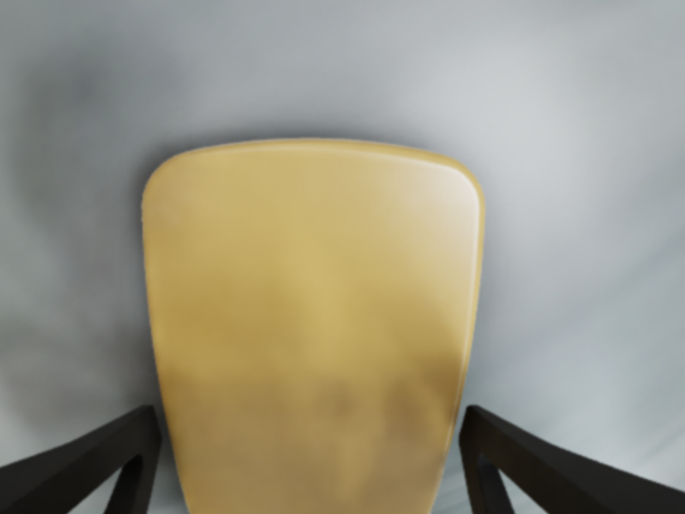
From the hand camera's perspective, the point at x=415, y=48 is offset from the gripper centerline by 4 inches up.
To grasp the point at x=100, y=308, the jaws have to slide left.
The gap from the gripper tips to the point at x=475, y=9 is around 5 inches.
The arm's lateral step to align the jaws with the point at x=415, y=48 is 1 inch right.
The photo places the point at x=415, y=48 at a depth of 3 inches.
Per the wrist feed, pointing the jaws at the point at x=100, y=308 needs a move up.
